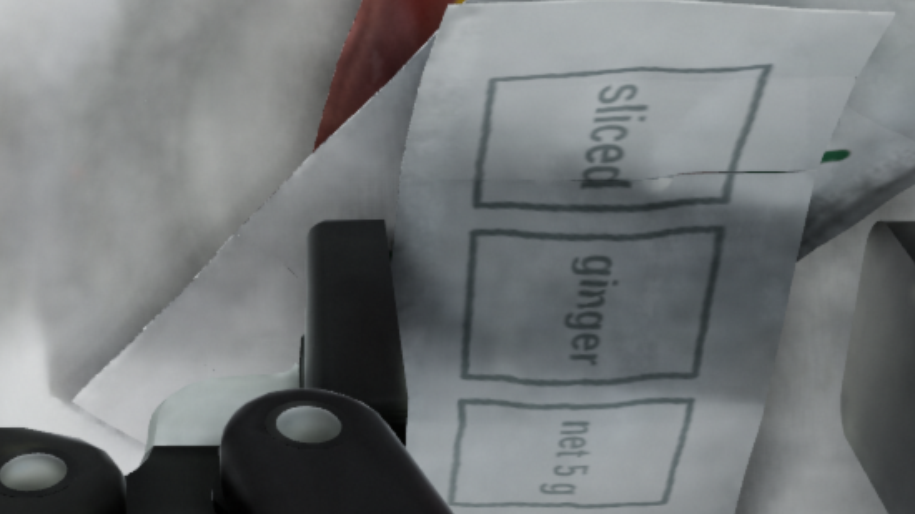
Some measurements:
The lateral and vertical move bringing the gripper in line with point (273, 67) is 0.03 m to the left and 0.02 m up.
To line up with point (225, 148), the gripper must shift left.
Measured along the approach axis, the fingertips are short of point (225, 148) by 0.03 m.
